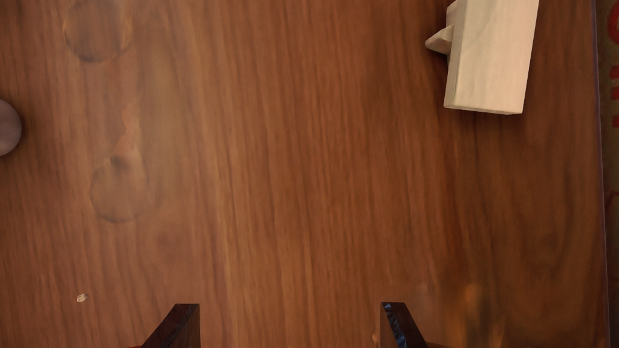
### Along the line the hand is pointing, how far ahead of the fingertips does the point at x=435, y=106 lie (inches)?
Around 3.5 inches to go.

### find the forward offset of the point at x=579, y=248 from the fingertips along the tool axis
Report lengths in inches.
About 3.5 inches along the axis.

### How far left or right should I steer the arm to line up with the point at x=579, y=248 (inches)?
5.7 inches right or so.

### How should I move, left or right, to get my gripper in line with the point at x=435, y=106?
Right, as far as I can tell.

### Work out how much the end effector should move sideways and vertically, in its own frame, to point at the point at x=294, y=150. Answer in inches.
The alignment correction needed for the point at x=294, y=150 in the gripper's own frame is 0.1 inches left and 2.1 inches up.

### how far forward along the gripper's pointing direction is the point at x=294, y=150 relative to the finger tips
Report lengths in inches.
3.4 inches forward.

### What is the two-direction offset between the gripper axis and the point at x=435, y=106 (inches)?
The gripper should go 2.7 inches right and 3.0 inches up.

